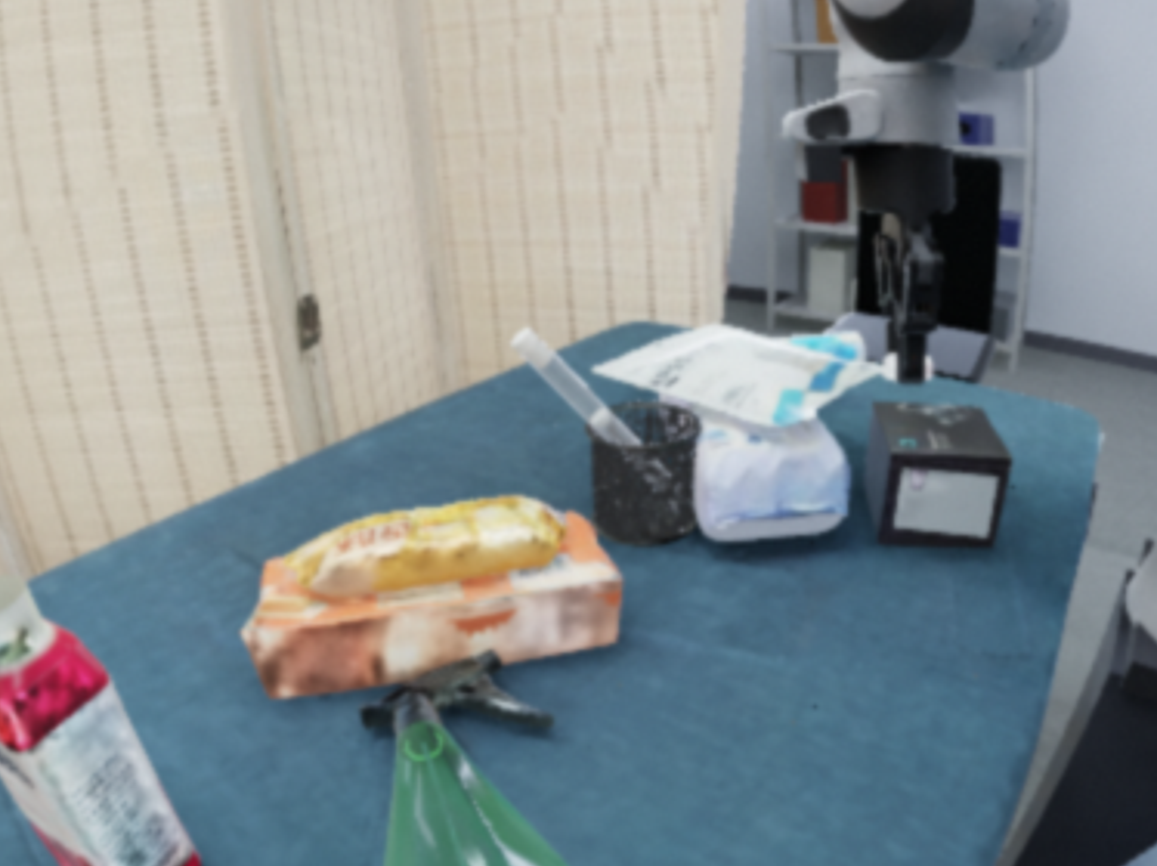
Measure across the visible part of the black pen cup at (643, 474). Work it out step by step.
Physical size: about 7.8 cm
Endpoints: (590, 474), (692, 474)
Size in the image = 692 - 590 = 102 px
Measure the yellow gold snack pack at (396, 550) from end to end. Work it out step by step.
Physical size: about 17.8 cm
Endpoints: (288, 567), (568, 525)
Size in the image = sqrt((568 - 288)^2 + (567 - 525)^2) = 283 px
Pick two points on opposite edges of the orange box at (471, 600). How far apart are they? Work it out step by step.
Physical size: about 23.1 cm
Endpoints: (242, 635), (621, 578)
Size in the image = sqrt((621 - 242)^2 + (635 - 578)^2) = 383 px
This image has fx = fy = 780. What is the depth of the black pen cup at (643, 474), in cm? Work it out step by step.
Distance = focal length * physical size / size in the image = 780 * 7.8 / 102 = 59.6 cm
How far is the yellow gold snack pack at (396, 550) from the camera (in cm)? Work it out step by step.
Distance = focal length * physical size / size in the image = 780 * 17.8 / 283 = 49.1 cm
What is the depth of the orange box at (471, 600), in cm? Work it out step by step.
Distance = focal length * physical size / size in the image = 780 * 23.1 / 383 = 47.0 cm
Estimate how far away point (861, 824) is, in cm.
32.3
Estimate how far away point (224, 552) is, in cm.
63.3
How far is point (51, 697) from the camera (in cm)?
25.3
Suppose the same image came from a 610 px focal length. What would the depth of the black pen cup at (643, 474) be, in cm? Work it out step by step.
Distance = focal length * physical size / size in the image = 610 * 7.8 / 102 = 46.6 cm
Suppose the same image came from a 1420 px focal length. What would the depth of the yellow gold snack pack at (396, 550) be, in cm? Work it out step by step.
Distance = focal length * physical size / size in the image = 1420 * 17.8 / 283 = 89.3 cm
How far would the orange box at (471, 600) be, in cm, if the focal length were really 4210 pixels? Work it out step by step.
Distance = focal length * physical size / size in the image = 4210 * 23.1 / 383 = 253.9 cm
